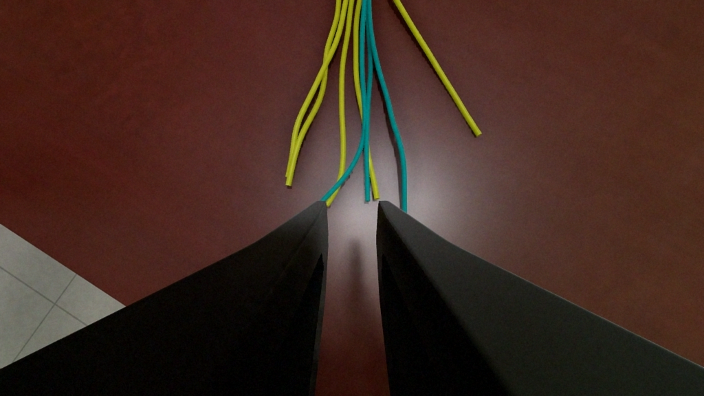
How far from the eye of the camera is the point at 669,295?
12.1cm

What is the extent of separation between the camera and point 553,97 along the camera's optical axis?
0.449ft

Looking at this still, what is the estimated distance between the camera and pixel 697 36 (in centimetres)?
14.3

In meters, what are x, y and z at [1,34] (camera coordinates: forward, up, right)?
(0.143, 0.084, -0.181)

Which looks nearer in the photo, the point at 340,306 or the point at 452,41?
the point at 340,306

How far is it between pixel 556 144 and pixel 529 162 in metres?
0.017

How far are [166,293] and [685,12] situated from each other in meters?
0.251

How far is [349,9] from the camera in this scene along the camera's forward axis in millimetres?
141

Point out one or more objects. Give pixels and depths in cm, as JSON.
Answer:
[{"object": "yellow wire", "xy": [355, 39], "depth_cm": 13.9}, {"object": "teal wire", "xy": [405, 202], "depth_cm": 12.3}]

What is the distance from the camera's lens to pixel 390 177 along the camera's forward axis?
13.0 cm

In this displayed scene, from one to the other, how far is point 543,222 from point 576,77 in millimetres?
77

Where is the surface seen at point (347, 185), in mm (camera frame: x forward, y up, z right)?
(129, 6, -2)

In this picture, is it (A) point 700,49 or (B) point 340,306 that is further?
(A) point 700,49

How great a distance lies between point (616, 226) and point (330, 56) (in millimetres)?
155

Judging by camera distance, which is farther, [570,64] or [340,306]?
[570,64]

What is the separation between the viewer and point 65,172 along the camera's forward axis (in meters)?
0.130

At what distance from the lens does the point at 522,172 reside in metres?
0.130

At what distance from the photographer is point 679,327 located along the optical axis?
119 mm
